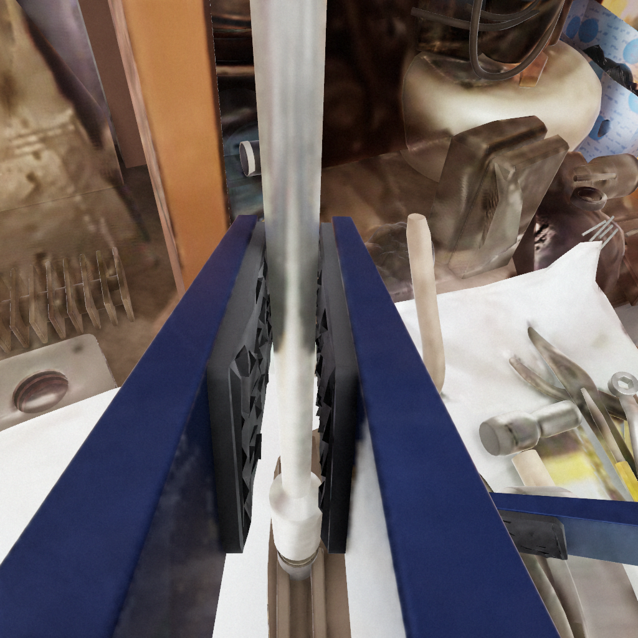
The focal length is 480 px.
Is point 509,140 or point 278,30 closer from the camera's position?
point 278,30

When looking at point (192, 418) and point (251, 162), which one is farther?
point (251, 162)

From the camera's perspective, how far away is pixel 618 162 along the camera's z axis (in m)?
0.638

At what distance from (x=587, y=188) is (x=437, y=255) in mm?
205

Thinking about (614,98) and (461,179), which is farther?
(614,98)

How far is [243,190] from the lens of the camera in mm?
541

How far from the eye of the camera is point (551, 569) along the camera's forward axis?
21.2 centimetres

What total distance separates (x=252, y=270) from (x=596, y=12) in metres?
1.150

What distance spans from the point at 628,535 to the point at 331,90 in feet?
2.252

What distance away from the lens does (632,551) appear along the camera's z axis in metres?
0.139

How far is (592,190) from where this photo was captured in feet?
2.003

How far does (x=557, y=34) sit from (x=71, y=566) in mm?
837

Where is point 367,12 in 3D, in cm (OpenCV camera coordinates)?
(6.9, -43.8, 67.9)

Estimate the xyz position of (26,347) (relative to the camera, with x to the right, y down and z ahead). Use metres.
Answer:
(-0.330, 0.032, 0.535)

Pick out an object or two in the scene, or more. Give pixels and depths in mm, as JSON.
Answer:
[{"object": "finned metal block", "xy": [114, 291], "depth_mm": 561}, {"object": "hammer", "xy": [509, 432], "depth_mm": 357}, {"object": "grey block", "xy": [491, 189], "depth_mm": 527}]

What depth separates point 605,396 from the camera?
40.1 cm

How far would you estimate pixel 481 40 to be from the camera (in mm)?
646

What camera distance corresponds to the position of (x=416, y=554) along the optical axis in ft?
0.084
